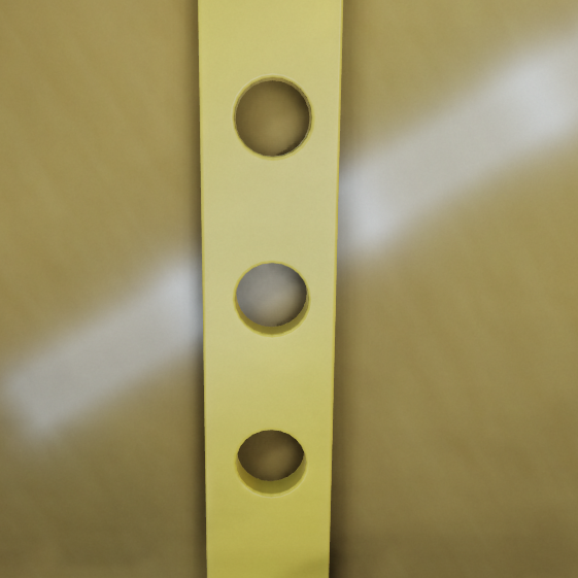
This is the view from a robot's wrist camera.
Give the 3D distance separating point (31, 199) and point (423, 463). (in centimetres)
around 8.5 cm
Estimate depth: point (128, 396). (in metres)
around 0.110 m
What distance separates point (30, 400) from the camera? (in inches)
around 4.3 in
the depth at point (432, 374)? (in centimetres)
around 11.1 cm
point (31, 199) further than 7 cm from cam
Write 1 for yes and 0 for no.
1
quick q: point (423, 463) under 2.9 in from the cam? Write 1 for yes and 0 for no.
0
